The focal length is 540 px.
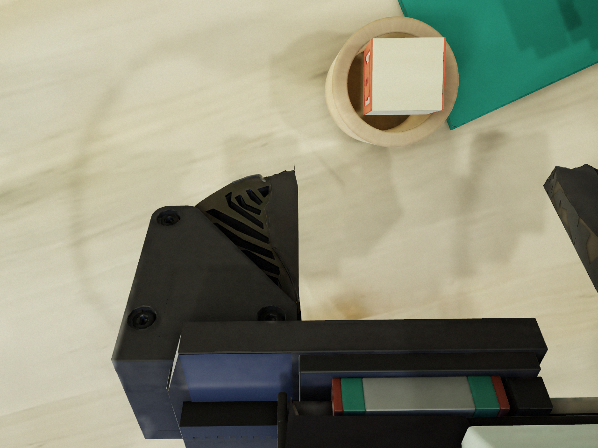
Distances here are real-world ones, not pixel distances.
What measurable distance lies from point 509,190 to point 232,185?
0.195 metres

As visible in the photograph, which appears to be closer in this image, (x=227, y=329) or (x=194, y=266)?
(x=227, y=329)

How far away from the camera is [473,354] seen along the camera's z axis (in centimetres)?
10.2

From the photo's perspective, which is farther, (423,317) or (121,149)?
(423,317)

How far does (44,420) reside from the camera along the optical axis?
13.30 inches

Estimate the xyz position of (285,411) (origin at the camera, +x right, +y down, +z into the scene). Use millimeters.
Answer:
(-2, 34, 97)

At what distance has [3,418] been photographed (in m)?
0.337

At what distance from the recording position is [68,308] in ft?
1.065

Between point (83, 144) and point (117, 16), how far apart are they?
73mm

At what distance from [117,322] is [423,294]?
0.608ft

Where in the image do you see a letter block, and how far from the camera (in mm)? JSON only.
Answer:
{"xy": [387, 75], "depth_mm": 220}

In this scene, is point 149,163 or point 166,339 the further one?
point 149,163

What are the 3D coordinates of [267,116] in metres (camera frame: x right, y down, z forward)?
(-0.018, -0.061, 0.305)

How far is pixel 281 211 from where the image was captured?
0.582 ft

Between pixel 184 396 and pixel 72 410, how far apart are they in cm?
26.5

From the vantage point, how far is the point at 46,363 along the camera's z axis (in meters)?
0.331

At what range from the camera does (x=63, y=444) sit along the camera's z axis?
34.1 cm

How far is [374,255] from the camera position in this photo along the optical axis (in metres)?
0.321
